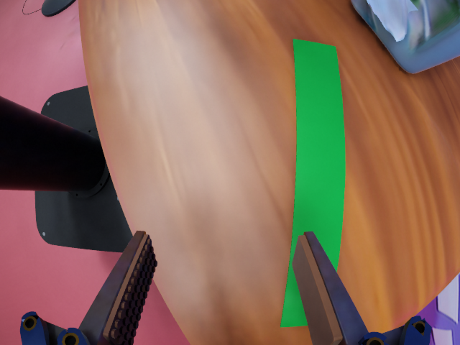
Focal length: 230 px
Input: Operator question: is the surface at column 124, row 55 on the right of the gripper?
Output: no
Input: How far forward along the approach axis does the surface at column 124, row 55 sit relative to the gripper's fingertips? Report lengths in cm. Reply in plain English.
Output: The surface at column 124, row 55 lies ahead of the gripper tips, along the gripper axis, by 15.7 centimetres.
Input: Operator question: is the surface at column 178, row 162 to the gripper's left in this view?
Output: yes
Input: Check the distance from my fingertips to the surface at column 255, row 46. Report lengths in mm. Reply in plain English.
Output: The Euclidean distance from the gripper fingertips to the surface at column 255, row 46 is 194 millimetres.
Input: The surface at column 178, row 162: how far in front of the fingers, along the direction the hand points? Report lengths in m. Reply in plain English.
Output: Only counting the approach direction, the surface at column 178, row 162 is forward of the fingertip plane by 0.100 metres.
